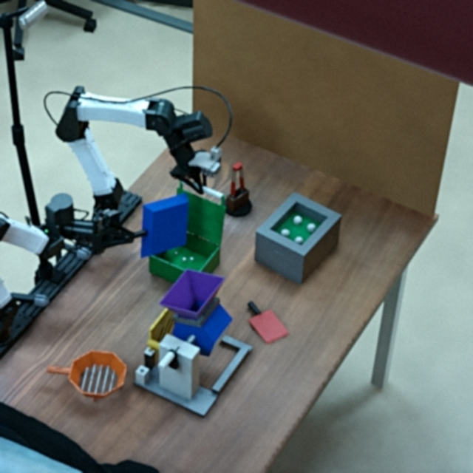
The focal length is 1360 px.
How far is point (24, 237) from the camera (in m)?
3.32
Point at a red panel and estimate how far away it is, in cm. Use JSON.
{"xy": [267, 321], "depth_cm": 358.8}
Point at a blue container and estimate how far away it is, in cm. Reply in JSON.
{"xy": [174, 210], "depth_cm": 350.9}
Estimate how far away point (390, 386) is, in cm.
440.4
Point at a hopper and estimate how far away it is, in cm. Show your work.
Location: (181, 294)
Edges: (176, 313), (207, 273)
Span in the image = sqrt((207 - 176)^2 + (313 - 273)^2) = 51 px
Actual span: about 13.0 cm
Depth = focal length * actual span / span in the image = 1360 * 13.0 / 51 = 346.7 cm
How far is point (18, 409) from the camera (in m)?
3.37
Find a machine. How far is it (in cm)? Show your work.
Location: (202, 335)
Edges: (163, 399), (226, 311)
Span in the image = sqrt((226 - 163)^2 + (399 - 311)^2) = 108 px
Actual span: about 27.2 cm
Depth = focal length * actual span / span in the image = 1360 * 27.2 / 108 = 342.5 cm
